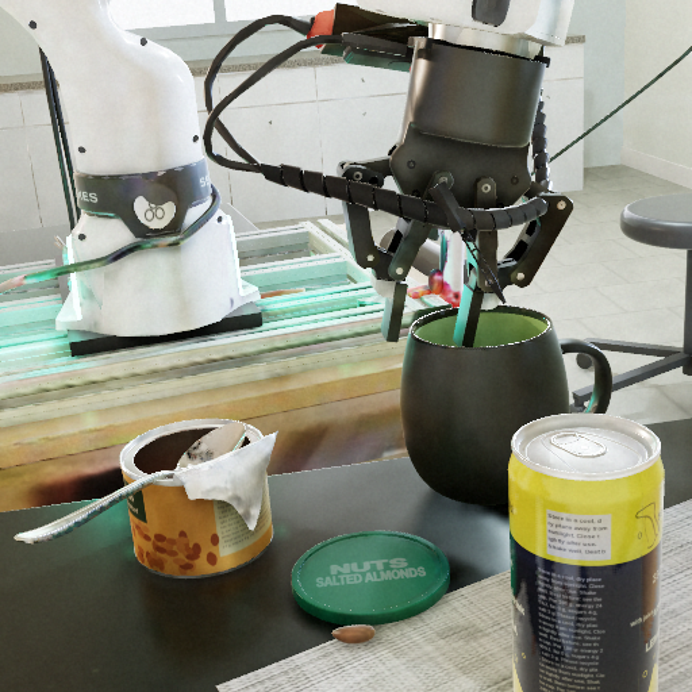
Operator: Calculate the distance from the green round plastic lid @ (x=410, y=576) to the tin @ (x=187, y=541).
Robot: roughly 0.127m
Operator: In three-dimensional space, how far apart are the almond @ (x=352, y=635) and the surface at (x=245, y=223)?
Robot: roughly 1.238m
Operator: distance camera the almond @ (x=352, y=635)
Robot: roughly 0.512m
